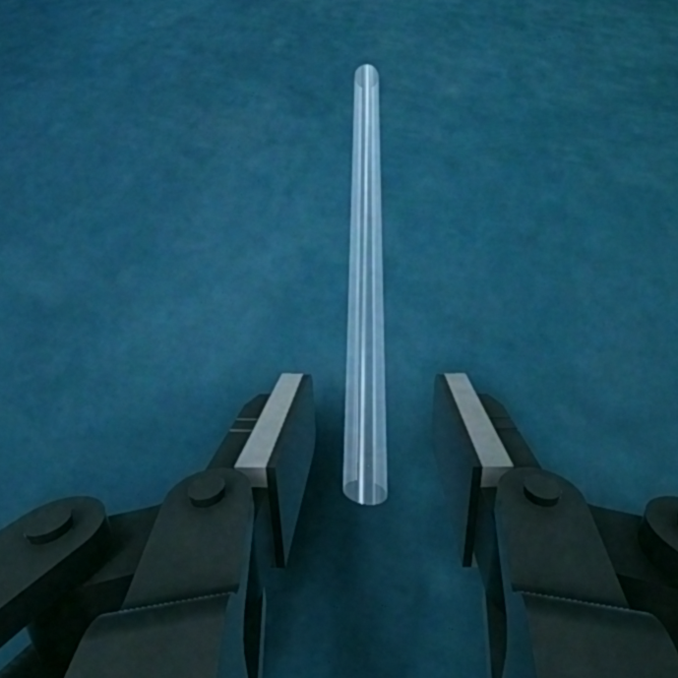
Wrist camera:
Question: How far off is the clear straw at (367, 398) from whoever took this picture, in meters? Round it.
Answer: 0.11 meters.

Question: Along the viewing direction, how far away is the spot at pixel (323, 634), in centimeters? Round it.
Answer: 9 centimeters.

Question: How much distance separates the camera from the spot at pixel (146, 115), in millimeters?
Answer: 189 millimeters.

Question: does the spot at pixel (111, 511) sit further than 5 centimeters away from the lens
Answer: Yes.

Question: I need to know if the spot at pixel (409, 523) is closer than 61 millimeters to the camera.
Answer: No.

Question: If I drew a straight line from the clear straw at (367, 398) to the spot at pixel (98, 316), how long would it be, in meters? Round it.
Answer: 0.09 meters.

